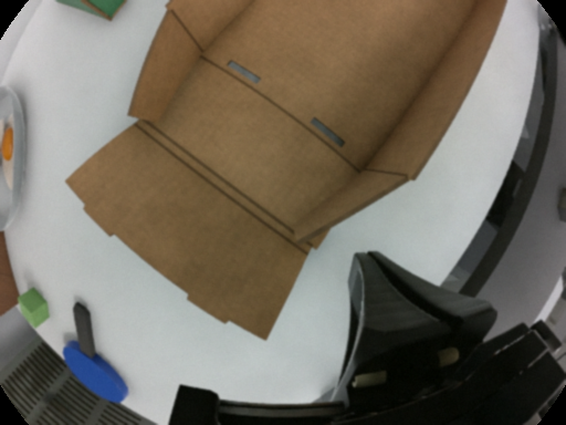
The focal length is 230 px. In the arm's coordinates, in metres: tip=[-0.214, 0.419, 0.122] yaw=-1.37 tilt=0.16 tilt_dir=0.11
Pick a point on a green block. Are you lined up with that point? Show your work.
Green block: at (40, 299)
Spot straight below the gripper: (345, 241)
Gap right in the image ≈ -0.358 m
Gap up in the image ≈ -0.099 m
Image right, in the arm's axes = (cos(yaw), sin(yaw)) = (cos(-1.37), sin(-1.37)) = (0.199, -0.980)
Image up, in the arm's axes = (-sin(yaw), cos(yaw)) = (0.980, 0.199)
Move = gap right × image right + gap up × image up = -0.358 × (0.199, -0.980) + (-0.099) × (0.980, 0.199) = (-0.168, 0.331) m
Goal = tip + move = (-0.214, 0.419) + (-0.168, 0.331) = (-0.382, 0.750) m
Length of the move = √((-0.168)² + 0.331²) = 0.371 m
Lined up (within 0.02 m)? 0.371 ≥ 0.02, so no
